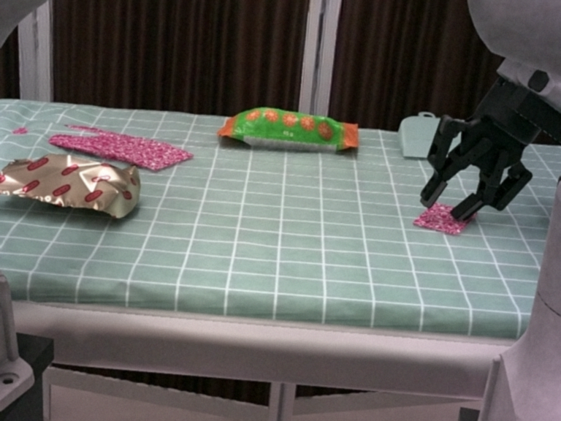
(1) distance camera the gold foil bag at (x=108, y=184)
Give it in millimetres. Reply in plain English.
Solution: 1009 mm from the camera.
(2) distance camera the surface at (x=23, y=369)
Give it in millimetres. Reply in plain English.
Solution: 694 mm from the camera.
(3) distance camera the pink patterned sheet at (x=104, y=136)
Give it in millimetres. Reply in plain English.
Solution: 1283 mm from the camera.
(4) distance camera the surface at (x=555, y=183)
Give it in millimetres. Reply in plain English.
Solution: 1264 mm from the camera.
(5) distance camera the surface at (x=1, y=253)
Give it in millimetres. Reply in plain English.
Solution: 924 mm from the camera.
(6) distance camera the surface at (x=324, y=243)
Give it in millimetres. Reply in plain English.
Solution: 1015 mm from the camera.
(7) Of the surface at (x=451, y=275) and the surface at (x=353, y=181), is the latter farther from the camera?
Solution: Yep
